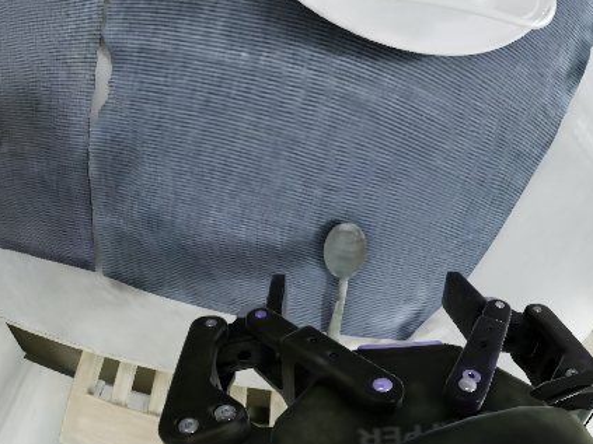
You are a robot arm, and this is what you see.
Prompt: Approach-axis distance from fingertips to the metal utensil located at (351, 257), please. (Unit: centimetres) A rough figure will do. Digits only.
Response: 7

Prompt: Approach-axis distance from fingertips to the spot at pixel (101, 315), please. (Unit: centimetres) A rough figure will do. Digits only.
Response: 10

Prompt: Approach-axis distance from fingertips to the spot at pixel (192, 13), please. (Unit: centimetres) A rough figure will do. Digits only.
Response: 3

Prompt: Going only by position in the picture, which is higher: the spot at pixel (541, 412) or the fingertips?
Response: The fingertips

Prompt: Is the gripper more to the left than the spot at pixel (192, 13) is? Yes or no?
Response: No

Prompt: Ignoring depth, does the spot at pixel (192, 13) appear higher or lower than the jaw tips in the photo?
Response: Higher

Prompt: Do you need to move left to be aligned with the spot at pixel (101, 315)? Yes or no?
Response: Yes

